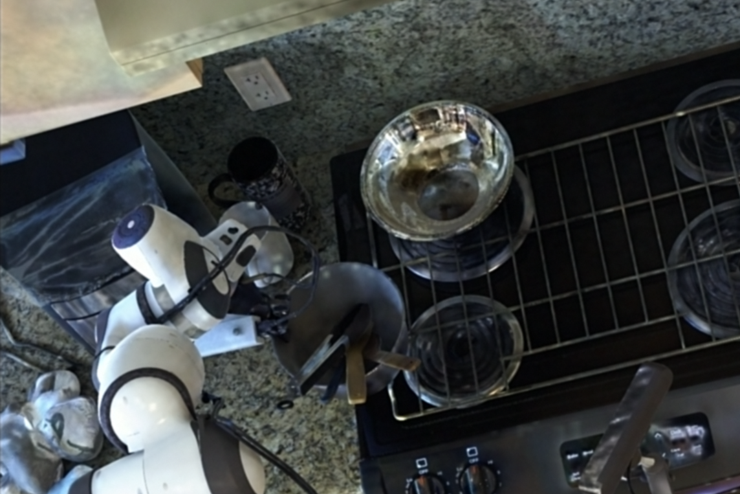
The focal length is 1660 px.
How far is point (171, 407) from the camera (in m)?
1.783
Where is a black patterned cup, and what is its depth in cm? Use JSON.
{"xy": [250, 157], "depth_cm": 260.4}
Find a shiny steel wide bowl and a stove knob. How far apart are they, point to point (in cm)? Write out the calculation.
Shiny steel wide bowl: pixel (422, 151), depth: about 259.0 cm
Stove knob: pixel (477, 476), depth: about 236.3 cm
Offset in the image plane: about 49.9 cm
Depth offset = 259.0 - 236.3 = 22.7 cm
Straight-line distance = sqrt(offset in the image plane^2 + depth offset^2) = sqrt(49.9^2 + 22.7^2) = 54.8 cm
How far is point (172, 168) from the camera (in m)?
2.507
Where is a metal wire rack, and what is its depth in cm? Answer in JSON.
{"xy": [630, 362], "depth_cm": 236.1}
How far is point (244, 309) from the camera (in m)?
2.251
